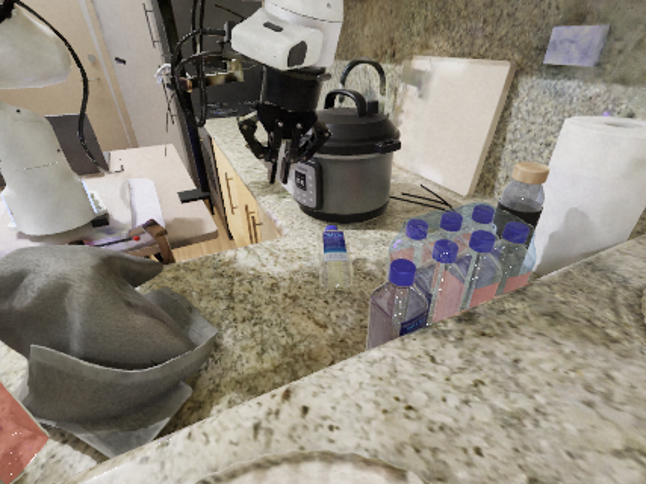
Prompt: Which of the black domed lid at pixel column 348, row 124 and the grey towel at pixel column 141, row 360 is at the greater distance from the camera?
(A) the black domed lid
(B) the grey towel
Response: A

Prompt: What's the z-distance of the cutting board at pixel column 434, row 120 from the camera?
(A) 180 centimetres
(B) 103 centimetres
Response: B

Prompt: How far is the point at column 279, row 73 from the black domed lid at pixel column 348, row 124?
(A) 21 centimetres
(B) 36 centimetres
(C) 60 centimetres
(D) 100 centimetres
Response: B

